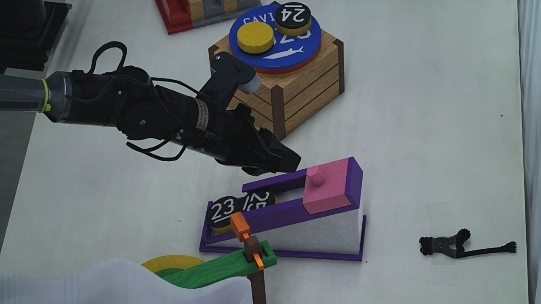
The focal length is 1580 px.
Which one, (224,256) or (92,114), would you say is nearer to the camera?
(92,114)

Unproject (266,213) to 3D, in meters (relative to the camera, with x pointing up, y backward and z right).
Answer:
(-0.078, -2.005, -0.005)

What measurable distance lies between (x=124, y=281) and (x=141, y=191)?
52.50 inches

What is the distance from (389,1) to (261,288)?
0.679 m

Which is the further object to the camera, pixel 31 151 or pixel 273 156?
pixel 31 151

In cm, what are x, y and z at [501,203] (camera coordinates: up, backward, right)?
(-6.8, -210.0, 30.8)

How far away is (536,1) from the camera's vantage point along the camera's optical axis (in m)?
2.010

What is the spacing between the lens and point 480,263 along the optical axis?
203.2 centimetres

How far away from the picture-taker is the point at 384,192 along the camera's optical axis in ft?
6.970

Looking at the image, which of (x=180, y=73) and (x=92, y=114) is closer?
(x=92, y=114)

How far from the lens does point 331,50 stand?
218.0 centimetres

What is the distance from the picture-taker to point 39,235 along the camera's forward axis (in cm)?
210.3

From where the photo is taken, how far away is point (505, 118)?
2.208m

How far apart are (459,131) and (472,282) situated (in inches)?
10.53

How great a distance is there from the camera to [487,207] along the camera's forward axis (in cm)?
209.6

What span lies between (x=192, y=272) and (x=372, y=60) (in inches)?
23.89

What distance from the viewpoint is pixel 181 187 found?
2.149 meters
